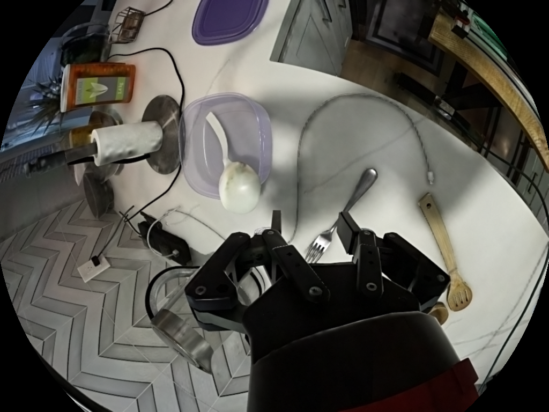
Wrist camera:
- Next: depth of the dark grey bowl at [96, 191] minus depth of the spot at [222, 403]. Measure in centimeters.
- Around 25.1 cm, I think.
- Estimate how far from the lens the silver fork at [368, 177] is. Measure in centimeters.
- Estimated at 25.3 cm.
- What's the z-distance of the spot at [480, 183] from the camera? Measure in centimeters.
- The camera is 17.4 cm from the spot at [480, 183].
